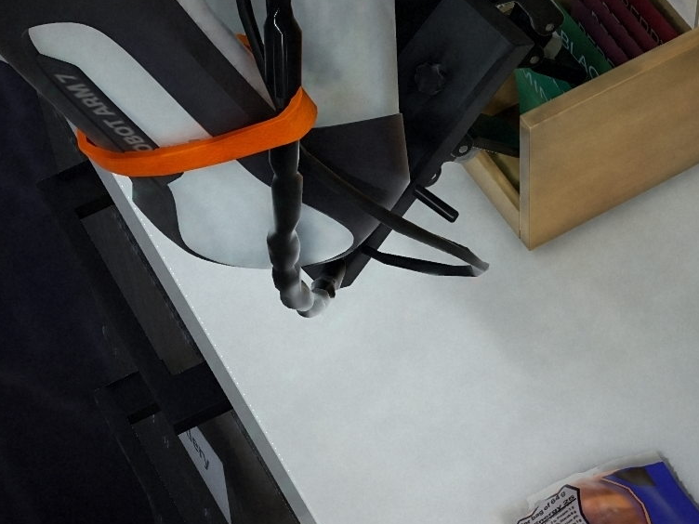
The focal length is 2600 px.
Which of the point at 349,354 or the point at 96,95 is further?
the point at 349,354

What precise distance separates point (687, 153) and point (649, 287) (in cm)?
7.2

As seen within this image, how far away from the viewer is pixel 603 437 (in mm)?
1187

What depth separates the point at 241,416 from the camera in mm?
1243

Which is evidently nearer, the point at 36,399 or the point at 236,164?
the point at 236,164

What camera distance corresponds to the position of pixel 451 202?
1267mm

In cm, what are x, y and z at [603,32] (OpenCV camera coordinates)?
(11.9, -10.8, 121.8)

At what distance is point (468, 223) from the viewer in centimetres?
125.9

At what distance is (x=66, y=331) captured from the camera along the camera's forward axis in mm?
2284

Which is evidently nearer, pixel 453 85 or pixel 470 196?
pixel 453 85

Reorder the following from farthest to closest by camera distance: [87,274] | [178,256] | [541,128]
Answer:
[87,274]
[178,256]
[541,128]

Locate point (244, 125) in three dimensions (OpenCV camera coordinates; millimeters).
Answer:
(-34, -45, 858)

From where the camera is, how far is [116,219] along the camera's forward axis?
153.4 cm

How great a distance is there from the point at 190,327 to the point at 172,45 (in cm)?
47.8

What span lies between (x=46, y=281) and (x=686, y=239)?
1.154 m

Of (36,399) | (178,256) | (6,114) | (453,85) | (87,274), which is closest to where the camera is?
(453,85)

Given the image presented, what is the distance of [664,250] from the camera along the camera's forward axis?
124.2cm

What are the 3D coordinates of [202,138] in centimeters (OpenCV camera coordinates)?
(-4.9, -4.1, 86.2)

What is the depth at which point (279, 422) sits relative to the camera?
1203 mm

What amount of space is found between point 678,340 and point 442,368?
11.1 centimetres

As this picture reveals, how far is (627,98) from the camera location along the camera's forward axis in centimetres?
119.1

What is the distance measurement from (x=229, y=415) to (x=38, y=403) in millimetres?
811

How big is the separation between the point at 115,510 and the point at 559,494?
1.083 meters
